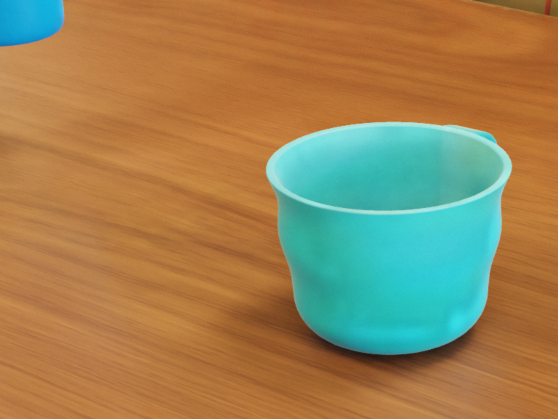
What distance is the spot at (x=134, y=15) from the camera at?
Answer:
741 mm
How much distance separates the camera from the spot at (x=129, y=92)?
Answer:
665 mm
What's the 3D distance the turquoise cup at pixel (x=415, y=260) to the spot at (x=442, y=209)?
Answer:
14 mm
